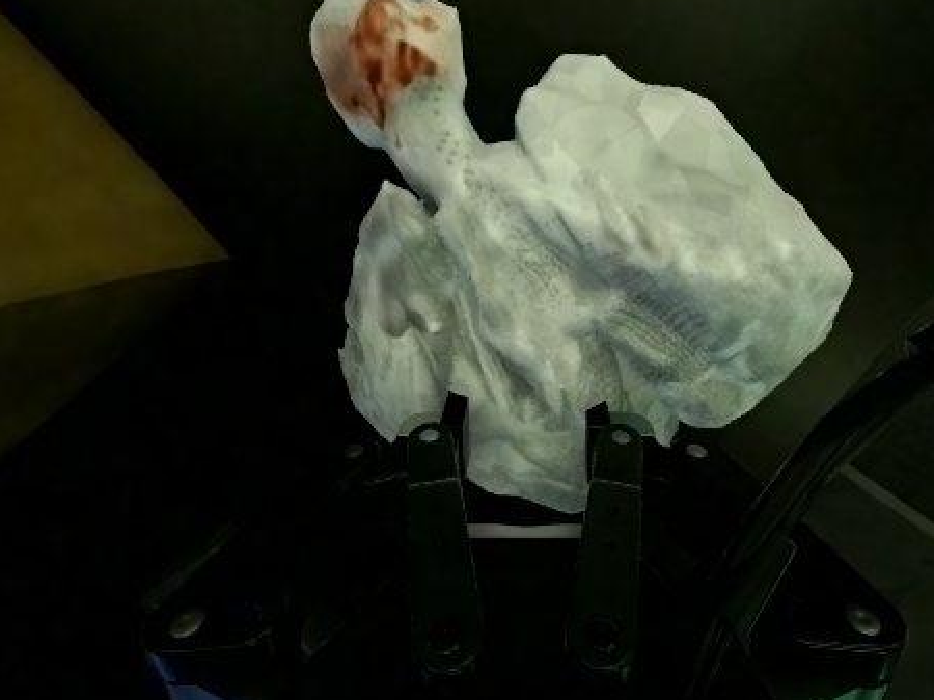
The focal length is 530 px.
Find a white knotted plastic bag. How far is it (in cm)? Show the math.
Pixel: (517, 262)
Endpoints: (469, 427), (616, 66)
Apparent size = √((616 - 469)² + (427 - 66)²) = 390 px
Real size ≈ 11.4 cm
Distance from the camera = focal length · real size / apparent size = 530 · 11.4 / 390 = 15.5 cm
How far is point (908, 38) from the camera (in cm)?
22.1
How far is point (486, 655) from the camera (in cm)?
9.1
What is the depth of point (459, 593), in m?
0.095
